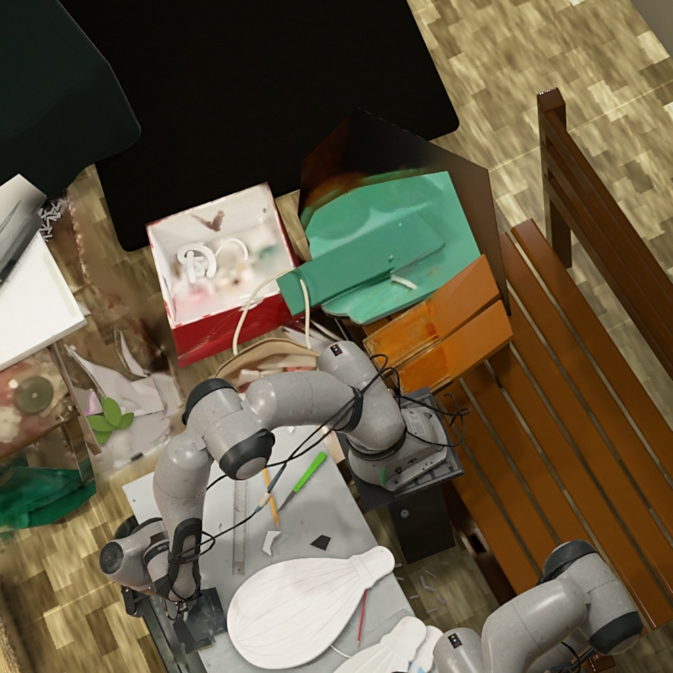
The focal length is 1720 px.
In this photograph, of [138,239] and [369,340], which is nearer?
[369,340]

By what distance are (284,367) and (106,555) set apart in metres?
1.081

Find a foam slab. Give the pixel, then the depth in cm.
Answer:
(27, 211), 440.5 cm

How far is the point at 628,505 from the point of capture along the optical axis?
406.0 cm

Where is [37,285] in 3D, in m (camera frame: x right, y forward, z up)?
(-0.752, 4.340, 0.128)

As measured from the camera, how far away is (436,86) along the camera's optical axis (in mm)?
5023

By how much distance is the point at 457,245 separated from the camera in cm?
438.0

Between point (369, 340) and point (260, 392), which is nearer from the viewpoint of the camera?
point (260, 392)

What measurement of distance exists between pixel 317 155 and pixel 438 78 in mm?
626

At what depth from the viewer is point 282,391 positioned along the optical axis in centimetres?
337.1

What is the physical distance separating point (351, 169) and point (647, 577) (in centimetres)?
133.9

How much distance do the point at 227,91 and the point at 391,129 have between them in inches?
28.75

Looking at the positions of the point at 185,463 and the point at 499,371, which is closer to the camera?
the point at 185,463

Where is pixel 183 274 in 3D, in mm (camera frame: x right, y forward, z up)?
(-416, 4666, 168)

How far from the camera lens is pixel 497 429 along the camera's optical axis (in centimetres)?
419.1

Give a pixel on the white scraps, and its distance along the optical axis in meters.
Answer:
(120,389), 4.768 meters

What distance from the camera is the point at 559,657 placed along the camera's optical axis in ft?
10.438

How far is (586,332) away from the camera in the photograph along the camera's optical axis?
426.9cm

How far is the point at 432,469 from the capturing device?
387.4 centimetres
